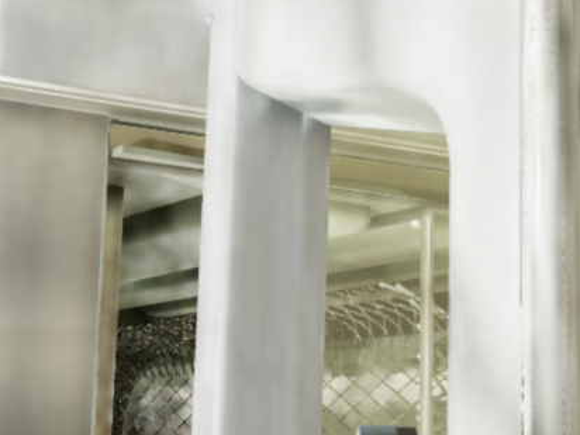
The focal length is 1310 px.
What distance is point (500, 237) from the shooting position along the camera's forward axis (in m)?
0.146

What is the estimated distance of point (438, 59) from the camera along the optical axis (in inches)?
6.15

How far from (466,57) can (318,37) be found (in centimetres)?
2.5

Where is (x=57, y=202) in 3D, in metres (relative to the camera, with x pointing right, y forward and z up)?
(-0.047, 0.262, 0.003)

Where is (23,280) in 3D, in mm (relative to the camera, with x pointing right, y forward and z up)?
(-52, 257, -12)

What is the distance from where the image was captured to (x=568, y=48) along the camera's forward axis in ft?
0.486

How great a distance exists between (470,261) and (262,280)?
0.135 feet

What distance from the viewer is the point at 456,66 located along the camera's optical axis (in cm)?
15.4

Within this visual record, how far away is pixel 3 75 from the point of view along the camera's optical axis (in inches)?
9.90

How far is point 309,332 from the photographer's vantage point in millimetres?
188

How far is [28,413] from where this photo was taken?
25.3 centimetres

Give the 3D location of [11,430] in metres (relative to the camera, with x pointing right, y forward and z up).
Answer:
(-0.054, 0.251, -0.041)

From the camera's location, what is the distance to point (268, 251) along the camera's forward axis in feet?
0.599

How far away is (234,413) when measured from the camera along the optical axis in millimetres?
174
